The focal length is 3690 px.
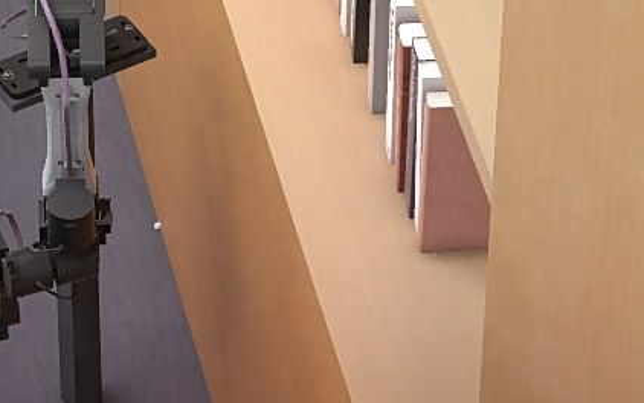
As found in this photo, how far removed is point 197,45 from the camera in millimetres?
4787

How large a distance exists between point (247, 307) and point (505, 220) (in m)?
1.558

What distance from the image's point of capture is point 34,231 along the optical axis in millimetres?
5387

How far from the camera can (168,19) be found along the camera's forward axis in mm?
5016

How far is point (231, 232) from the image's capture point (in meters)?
4.728

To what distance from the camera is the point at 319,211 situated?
13.901ft

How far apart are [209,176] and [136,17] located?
21.75 inches

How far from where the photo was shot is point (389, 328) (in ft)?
13.437

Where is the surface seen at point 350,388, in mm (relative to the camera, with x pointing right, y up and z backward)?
(31, -204, -4026)

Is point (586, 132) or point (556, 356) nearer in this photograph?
point (586, 132)

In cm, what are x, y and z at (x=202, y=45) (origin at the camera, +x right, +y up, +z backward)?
(-15.4, 20.1, -474.7)

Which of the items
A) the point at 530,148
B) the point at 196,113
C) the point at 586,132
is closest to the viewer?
the point at 586,132

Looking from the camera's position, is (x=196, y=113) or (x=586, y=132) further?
(x=196, y=113)

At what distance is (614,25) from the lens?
2.706 m

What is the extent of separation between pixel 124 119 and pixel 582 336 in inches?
106.05

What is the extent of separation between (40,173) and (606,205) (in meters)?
2.753

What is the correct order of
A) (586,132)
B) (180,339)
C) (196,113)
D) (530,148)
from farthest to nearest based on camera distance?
(180,339) → (196,113) → (530,148) → (586,132)

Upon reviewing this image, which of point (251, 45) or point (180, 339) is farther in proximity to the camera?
point (180, 339)

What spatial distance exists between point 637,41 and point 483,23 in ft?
2.402

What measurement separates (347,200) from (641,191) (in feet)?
5.141

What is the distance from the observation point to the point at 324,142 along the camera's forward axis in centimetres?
432.6

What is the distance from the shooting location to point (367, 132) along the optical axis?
14.243 feet

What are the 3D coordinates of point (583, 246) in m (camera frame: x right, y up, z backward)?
(0.205, -0.035, -2.890)
